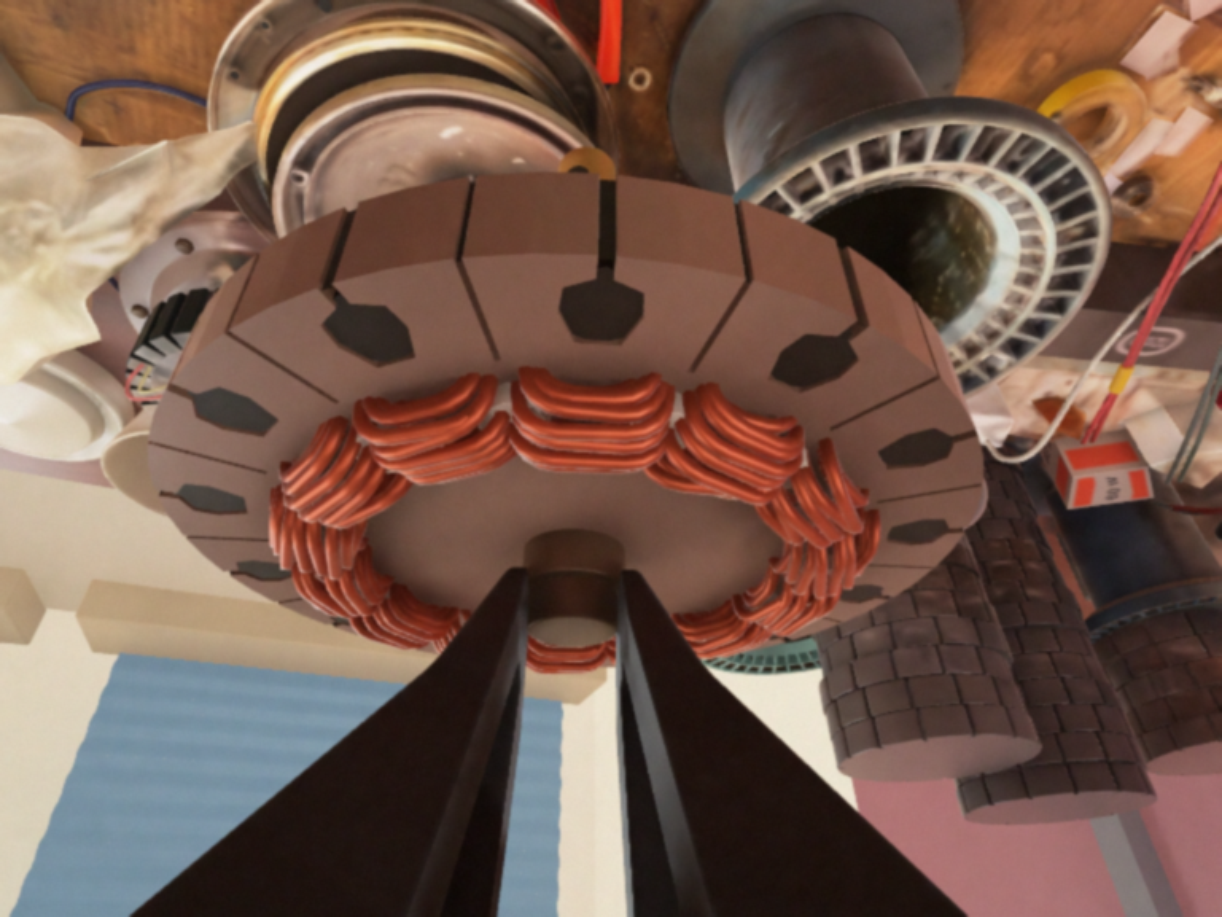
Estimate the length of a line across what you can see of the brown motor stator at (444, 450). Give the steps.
Actual span ≈ 11.4 cm
Edges: (168, 515), (938, 335)
Span in pixels = sqrt((938 - 168)^2 + (515 - 335)^2) = 791 px
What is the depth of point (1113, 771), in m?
0.466
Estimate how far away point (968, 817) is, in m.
0.527
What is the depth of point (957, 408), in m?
0.088
